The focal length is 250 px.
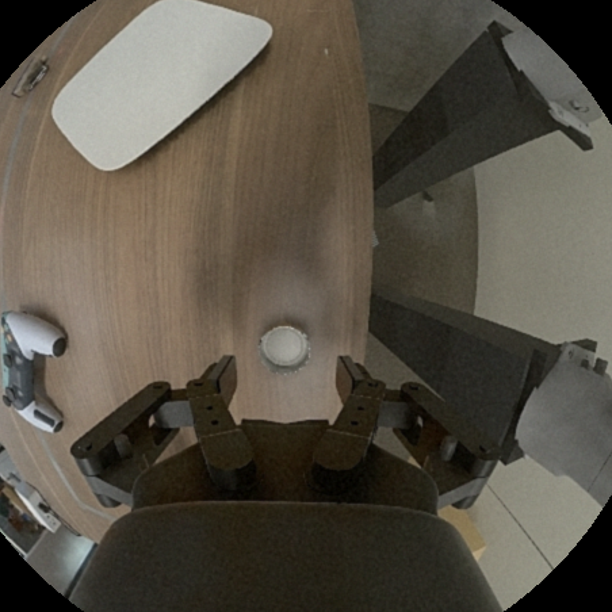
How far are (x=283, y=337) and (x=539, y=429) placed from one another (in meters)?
0.327

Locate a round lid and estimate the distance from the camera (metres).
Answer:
(286,348), 0.198 metres

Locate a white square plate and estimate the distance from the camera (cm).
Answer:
(102, 96), 13.6 cm

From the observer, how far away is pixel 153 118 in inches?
5.77

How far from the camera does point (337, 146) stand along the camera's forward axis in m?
0.175

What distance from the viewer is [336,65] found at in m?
0.159

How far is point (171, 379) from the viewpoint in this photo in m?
0.198

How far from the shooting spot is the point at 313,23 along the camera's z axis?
14.6cm

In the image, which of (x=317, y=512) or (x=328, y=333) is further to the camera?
(x=328, y=333)

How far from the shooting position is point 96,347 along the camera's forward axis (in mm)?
187

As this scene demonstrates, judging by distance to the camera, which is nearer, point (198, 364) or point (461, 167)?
point (198, 364)

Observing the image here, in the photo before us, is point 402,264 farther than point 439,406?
Yes

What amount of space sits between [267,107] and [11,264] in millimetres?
362

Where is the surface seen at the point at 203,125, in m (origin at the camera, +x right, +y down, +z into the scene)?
(-0.084, -0.153, 0.163)

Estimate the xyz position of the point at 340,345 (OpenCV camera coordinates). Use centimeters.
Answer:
(2.8, 3.2, 20.2)

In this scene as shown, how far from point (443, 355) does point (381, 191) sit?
1.991 ft

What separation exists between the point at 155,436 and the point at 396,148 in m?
0.772

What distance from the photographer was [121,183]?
165 millimetres

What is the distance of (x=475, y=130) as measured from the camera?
304 millimetres
